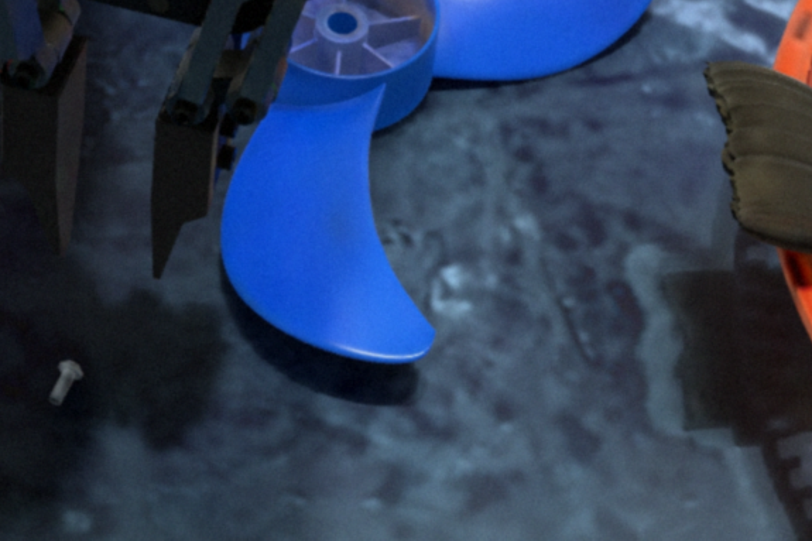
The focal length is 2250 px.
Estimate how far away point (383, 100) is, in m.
0.572
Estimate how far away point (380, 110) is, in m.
0.575
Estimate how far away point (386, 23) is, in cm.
59.0
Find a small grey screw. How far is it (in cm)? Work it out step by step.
Location: (74, 369)
Opposite edges: (48, 399), (76, 363)
Size in pixels = sqrt((76 - 48)**2 + (399 - 363)**2) = 46 px
True size ~ 1.0 cm
Depth = focal length * true size / size in pixels = 2250 * 1.0 / 46 = 48.9 cm
